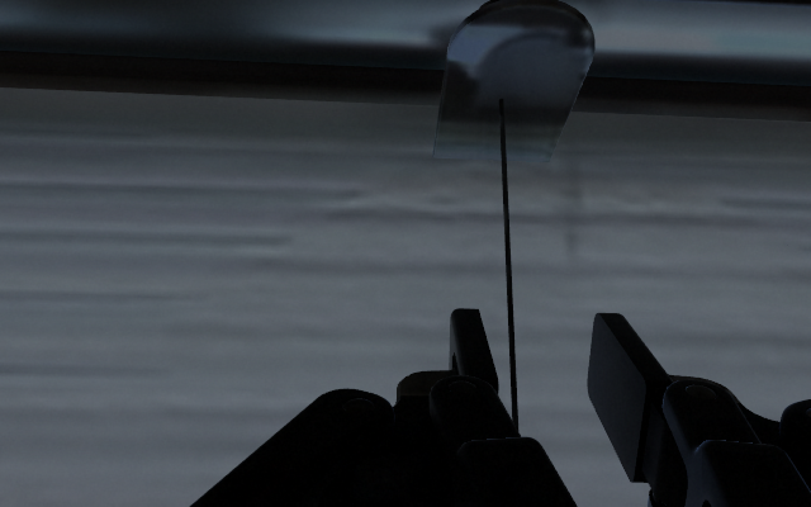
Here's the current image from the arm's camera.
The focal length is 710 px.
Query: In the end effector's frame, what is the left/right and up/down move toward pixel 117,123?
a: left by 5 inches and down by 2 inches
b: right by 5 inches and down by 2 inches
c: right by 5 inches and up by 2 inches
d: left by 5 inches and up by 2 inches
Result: d: left by 5 inches and up by 2 inches
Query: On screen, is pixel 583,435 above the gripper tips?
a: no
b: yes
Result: a: no
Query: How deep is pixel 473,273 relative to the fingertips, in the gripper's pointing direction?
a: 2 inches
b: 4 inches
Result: a: 2 inches
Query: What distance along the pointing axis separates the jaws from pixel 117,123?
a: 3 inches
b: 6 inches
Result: a: 3 inches
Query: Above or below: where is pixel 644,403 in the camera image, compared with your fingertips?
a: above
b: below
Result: b: below
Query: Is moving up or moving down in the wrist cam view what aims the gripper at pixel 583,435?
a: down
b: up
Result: a: down
